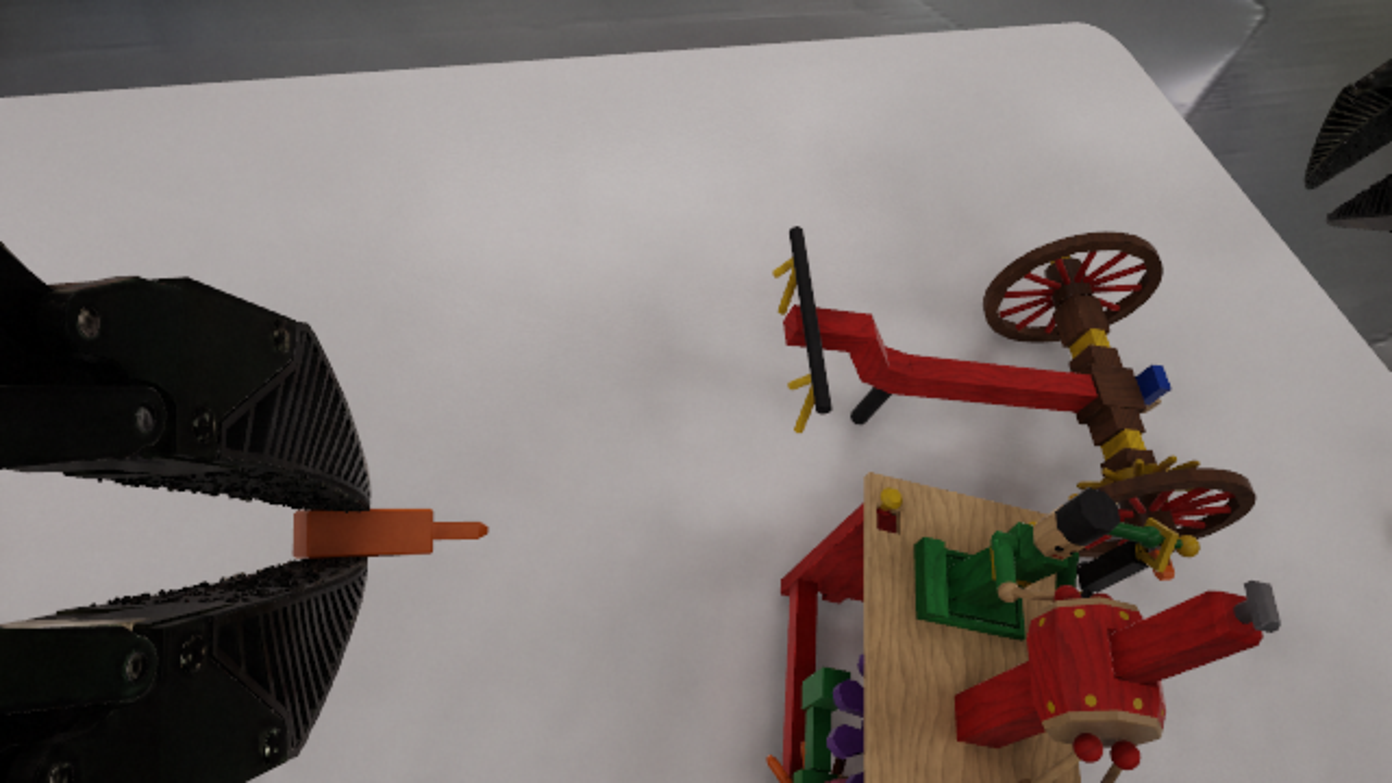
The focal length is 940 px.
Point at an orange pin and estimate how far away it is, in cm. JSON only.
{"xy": [405, 533], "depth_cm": 20.0}
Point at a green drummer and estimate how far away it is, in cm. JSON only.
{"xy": [1018, 564], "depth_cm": 31.6}
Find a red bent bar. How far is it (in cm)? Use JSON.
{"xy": [1003, 390], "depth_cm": 48.9}
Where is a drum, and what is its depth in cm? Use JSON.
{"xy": [1064, 627], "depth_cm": 27.1}
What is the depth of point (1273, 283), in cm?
70.2
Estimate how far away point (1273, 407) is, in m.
0.63
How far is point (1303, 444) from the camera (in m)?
0.62
